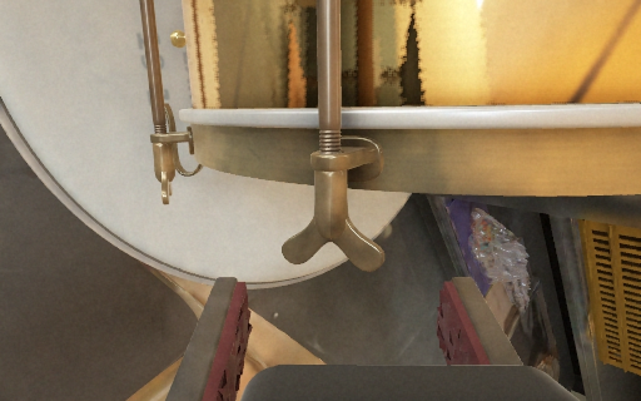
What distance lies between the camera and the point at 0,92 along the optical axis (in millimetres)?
257

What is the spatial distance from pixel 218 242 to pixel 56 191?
12.5 cm

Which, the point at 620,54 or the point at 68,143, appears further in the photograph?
the point at 68,143

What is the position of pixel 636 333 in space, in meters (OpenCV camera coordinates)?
(0.773, 0.326, 1.054)

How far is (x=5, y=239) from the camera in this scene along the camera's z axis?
67.2 cm

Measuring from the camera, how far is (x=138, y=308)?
0.826 m

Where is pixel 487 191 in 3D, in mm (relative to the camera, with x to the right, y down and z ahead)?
(50, -3, 128)

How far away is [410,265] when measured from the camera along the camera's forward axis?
1.391 meters

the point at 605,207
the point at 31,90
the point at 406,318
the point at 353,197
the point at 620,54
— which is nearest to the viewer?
the point at 620,54

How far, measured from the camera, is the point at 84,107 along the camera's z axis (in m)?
0.282

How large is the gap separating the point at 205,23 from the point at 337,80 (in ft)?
0.284

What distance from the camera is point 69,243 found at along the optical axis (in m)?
0.732

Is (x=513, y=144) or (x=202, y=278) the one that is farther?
(x=202, y=278)

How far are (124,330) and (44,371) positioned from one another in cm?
13.6

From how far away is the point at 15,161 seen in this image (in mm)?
666

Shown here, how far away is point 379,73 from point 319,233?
2.07 inches

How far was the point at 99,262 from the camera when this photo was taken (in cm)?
76.8
